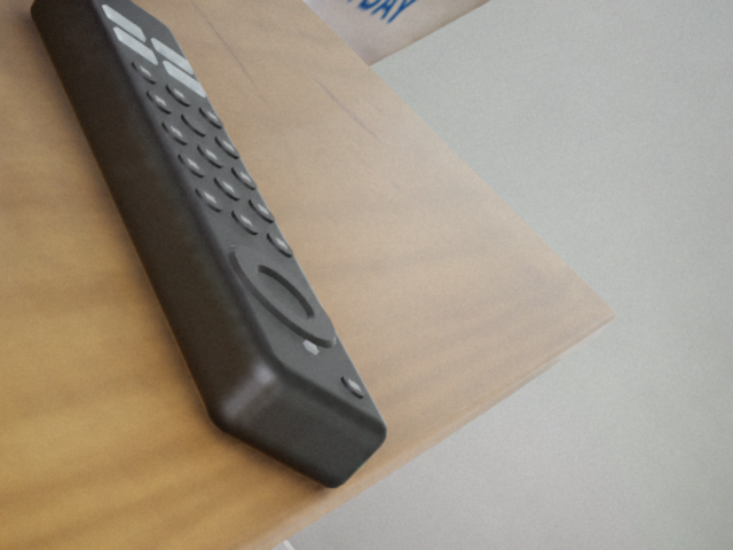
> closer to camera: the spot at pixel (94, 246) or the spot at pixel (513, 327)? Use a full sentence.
For the spot at pixel (94, 246) versus the spot at pixel (513, 327), closer to the camera is the spot at pixel (94, 246).
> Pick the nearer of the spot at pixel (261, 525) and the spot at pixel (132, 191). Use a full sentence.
Depth-wise, of the spot at pixel (261, 525) and the spot at pixel (132, 191), the nearer is the spot at pixel (261, 525).
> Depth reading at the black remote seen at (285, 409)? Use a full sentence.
From the lens, the black remote seen at (285, 409) is about 342 mm away.
